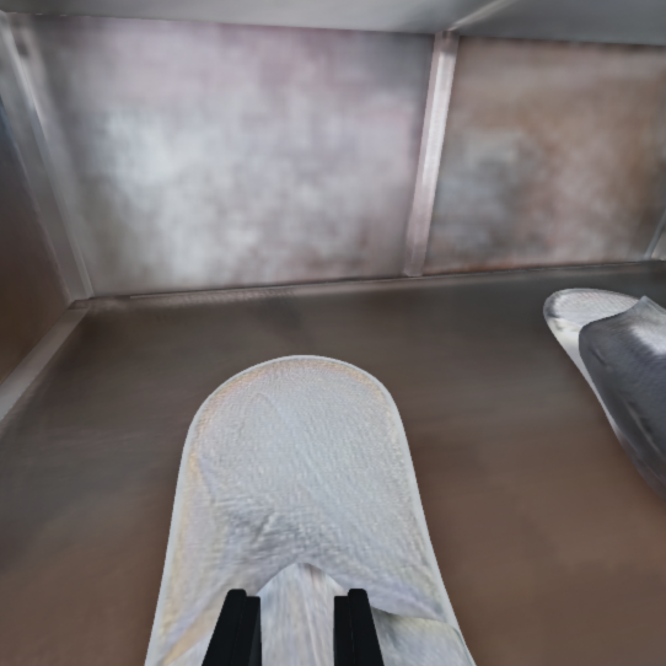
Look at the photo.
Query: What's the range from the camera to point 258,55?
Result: Around 0.321 m.
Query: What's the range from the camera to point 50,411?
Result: Around 0.226 m.
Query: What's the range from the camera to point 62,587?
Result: Around 0.141 m.
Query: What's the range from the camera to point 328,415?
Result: Around 0.210 m.
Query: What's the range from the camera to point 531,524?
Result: Around 0.175 m.
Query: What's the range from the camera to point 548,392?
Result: Around 0.262 m.
